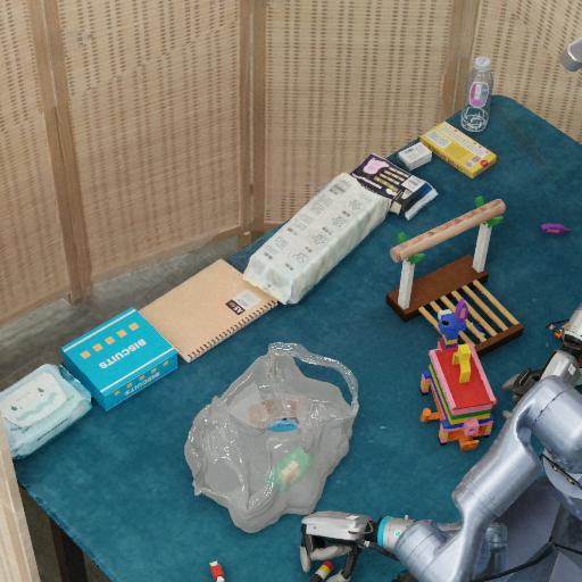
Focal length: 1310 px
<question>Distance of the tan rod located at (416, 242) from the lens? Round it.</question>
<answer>8 feet</answer>
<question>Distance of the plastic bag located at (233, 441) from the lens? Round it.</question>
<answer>7 feet</answer>
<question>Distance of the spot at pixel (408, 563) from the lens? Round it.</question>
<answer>6 feet</answer>
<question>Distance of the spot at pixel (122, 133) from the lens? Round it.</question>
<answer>10 feet</answer>
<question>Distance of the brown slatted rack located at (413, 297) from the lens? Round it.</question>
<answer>8 feet</answer>
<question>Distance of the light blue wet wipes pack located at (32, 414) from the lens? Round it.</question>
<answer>7 feet</answer>
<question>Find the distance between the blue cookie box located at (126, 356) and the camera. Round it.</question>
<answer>8 feet</answer>
